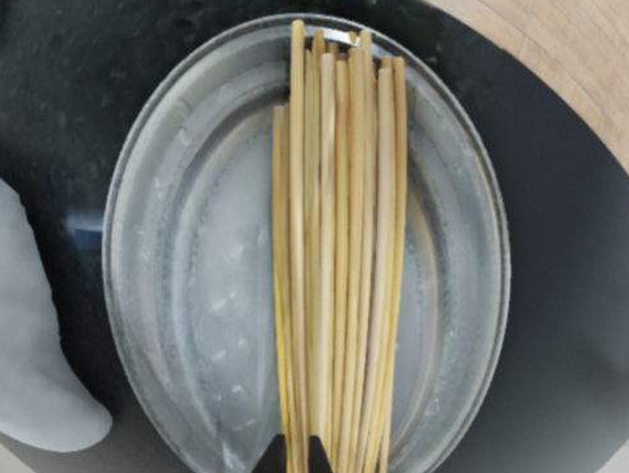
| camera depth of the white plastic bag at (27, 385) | 10 cm |
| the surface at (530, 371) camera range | 16 cm |
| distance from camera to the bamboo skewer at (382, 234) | 11 cm |
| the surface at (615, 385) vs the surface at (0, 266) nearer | The surface at (0, 266) |
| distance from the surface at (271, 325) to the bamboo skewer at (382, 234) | 7 cm |
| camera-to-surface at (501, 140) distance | 12 cm |
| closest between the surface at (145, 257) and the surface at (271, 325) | The surface at (145, 257) |
